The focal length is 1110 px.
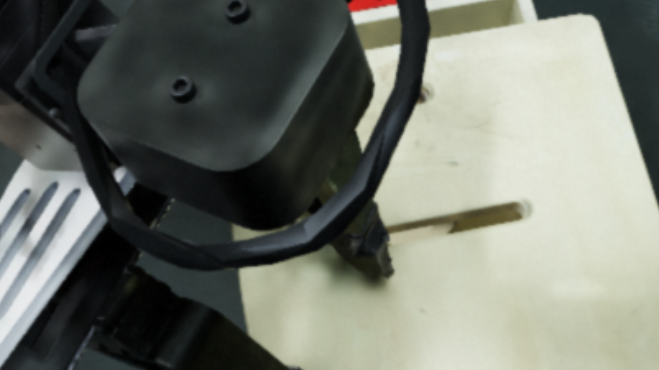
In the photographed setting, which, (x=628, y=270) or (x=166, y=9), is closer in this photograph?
(x=166, y=9)

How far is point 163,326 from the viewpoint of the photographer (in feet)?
0.979

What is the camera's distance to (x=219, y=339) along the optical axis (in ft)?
0.995

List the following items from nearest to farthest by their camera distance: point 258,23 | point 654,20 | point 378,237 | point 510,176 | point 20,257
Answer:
point 258,23, point 20,257, point 378,237, point 510,176, point 654,20

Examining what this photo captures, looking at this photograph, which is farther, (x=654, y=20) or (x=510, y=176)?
(x=654, y=20)

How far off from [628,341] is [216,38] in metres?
0.210

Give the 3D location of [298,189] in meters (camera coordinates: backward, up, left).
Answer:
(-0.220, -0.001, 0.006)

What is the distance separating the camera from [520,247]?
38.5 centimetres

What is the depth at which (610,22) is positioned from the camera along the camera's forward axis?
548 millimetres

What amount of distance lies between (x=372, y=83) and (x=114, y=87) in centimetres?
5.3

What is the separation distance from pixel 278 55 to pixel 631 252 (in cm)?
20.9

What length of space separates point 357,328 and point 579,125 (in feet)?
0.365

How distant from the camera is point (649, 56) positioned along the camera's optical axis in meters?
0.539

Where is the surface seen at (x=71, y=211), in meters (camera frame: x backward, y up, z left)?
(-0.282, -0.007, 0.065)

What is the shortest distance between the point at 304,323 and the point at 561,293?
0.088m

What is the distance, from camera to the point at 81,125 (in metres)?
0.236

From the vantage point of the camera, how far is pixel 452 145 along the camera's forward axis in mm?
401

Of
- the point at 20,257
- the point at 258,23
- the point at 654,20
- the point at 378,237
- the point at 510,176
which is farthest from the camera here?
the point at 654,20

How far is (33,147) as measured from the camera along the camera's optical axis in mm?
290

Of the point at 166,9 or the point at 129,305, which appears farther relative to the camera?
the point at 129,305

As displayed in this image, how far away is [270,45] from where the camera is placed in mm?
217

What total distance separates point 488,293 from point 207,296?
162 mm

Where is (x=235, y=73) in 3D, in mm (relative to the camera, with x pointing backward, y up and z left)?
(-216, 22, 18)
